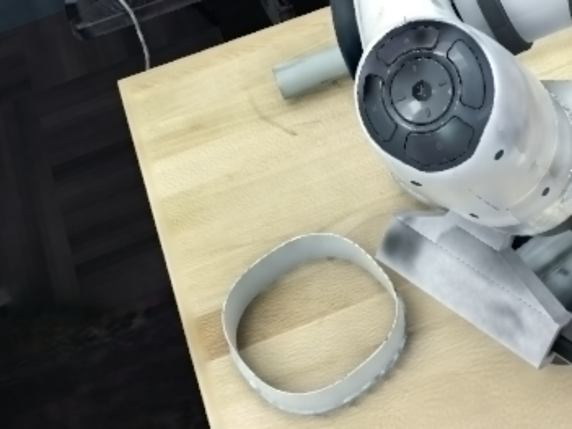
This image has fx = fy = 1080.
What's the minimum gripper opening that fits around the light grey ring? -> 135 millimetres
What is the distance between the camera and the light grey ring? -> It's 872 millimetres away.
What's the distance from my viewpoint to the grey cylinder seen at <308, 74>? -> About 974 millimetres from the camera.
